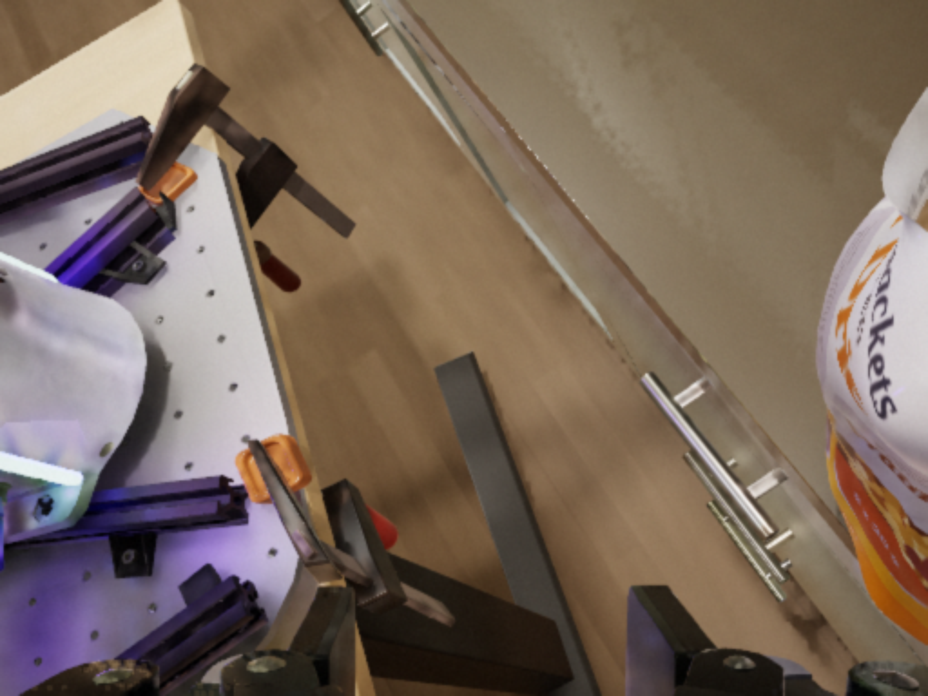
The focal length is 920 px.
The lateral correction needed for the spot at pixel x=724, y=307 is to the right.
The up/down offset of the spot at pixel x=724, y=307 from the tool axis, in the gripper's own frame, is 7 cm up.
In the wrist camera image, pointing straight at the spot at pixel x=883, y=365 requires the gripper to move up.
Distance from the claw tips to the spot at pixel x=352, y=526 is estimated at 42 cm.
To line the gripper up with the spot at pixel x=883, y=365, it needs to move 9 cm to the right.
The approach depth from the fingertips to the spot at pixel x=883, y=365 is about 4 cm.
